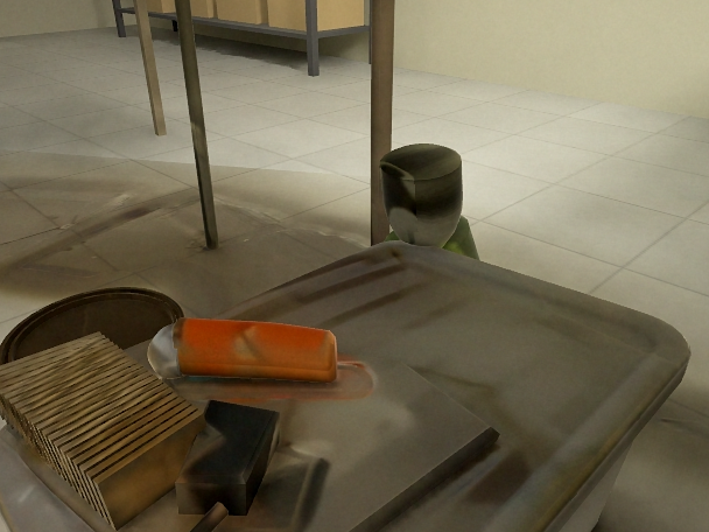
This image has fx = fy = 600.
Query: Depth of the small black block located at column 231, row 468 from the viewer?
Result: Roughly 0.33 m.
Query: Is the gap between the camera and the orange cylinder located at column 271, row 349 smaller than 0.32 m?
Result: No
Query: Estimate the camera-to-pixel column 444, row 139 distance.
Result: 1.78 m, roughly.
